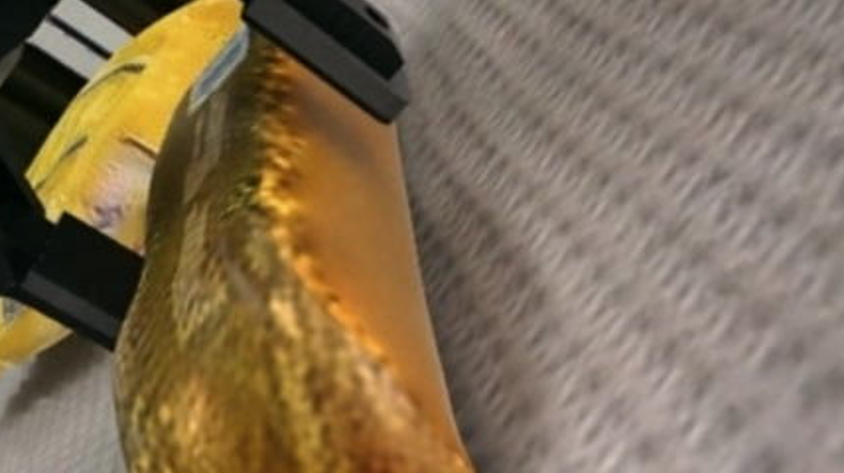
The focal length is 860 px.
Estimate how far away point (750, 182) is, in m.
0.121
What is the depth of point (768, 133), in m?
0.124
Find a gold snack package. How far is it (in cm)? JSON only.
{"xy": [320, 304], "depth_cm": 12.7}
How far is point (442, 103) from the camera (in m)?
0.221
